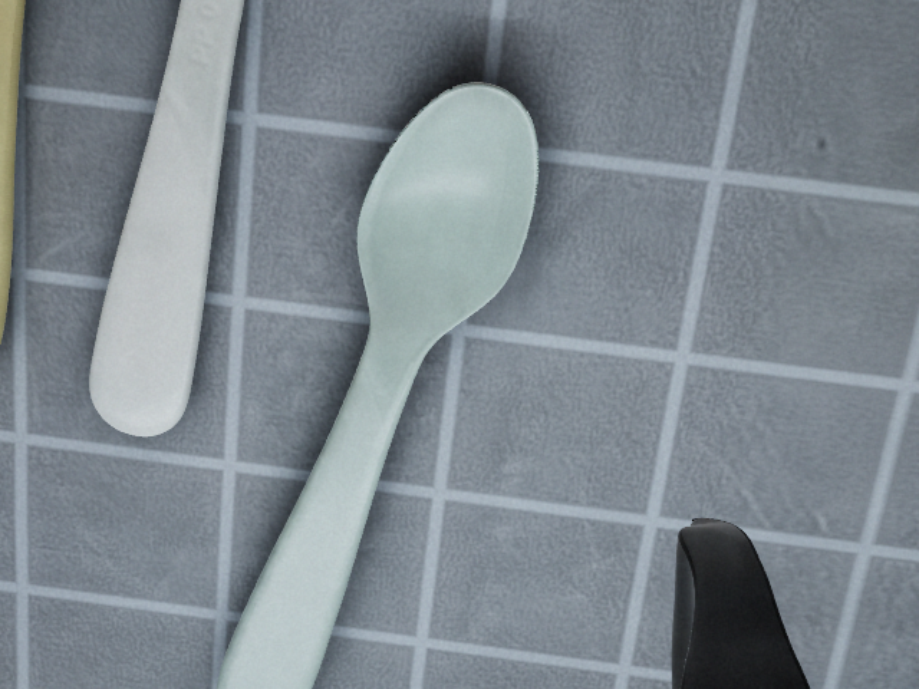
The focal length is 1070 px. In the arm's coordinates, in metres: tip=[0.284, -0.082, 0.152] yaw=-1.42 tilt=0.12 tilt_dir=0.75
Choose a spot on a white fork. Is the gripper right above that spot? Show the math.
White fork: at (144, 302)
Going straight down, the gripper lands at: (730, 314)
Error right in the picture ≈ -0.121 m
Error up in the picture ≈ 0.007 m
Picture right, in the arm's axes = (cos(yaw), sin(yaw)) = (cos(-1.42), sin(-1.42)) = (0.150, -0.989)
Picture up, in the arm's axes = (-sin(yaw), cos(yaw)) = (0.989, 0.150)
Move = error right × picture right + error up × picture up = -0.121 × (0.150, -0.989) + 0.007 × (0.989, 0.150) = (-0.011, 0.121) m
Goal = tip + move = (0.284, -0.082) + (-0.011, 0.121) = (0.273, 0.039) m
Length of the move = √((-0.011)² + 0.121²) = 0.121 m
Lined up (within 0.02 m)? 0.121 ≥ 0.02, so no
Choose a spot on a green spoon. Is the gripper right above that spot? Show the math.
Green spoon: at (412, 211)
Going straight down, the gripper lands at: (730, 314)
Error right in the picture ≈ -0.064 m
Error up in the picture ≈ 0.025 m
Picture right, in the arm's axes = (cos(yaw), sin(yaw)) = (cos(-1.42), sin(-1.42)) = (0.150, -0.989)
Picture up, in the arm's axes = (-sin(yaw), cos(yaw)) = (0.989, 0.150)
Move = error right × picture right + error up × picture up = -0.064 × (0.150, -0.989) + 0.025 × (0.989, 0.150) = (0.015, 0.067) m
Goal = tip + move = (0.284, -0.082) + (0.015, 0.067) = (0.299, -0.015) m
Length of the move = √(0.015² + 0.067²) = 0.069 m
Lined up (within 0.02 m)? 0.069 ≥ 0.02, so no
